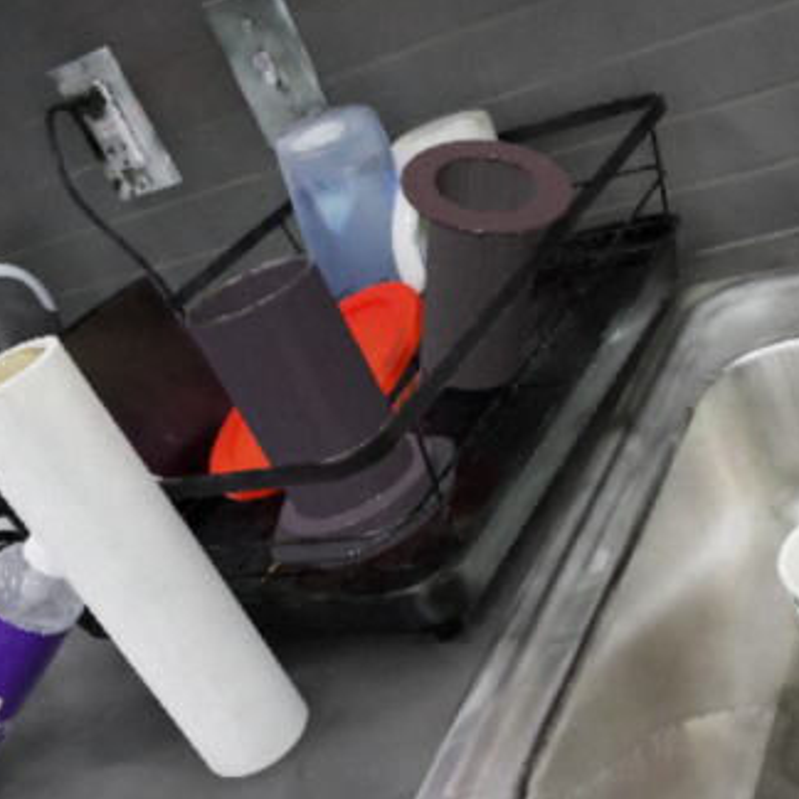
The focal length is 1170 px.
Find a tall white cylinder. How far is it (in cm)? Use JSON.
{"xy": [62, 427], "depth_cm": 44.2}
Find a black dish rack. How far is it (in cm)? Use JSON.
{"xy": [558, 233], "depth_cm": 58.8}
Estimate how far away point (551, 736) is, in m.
0.473
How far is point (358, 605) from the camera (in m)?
0.529
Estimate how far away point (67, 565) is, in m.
0.468
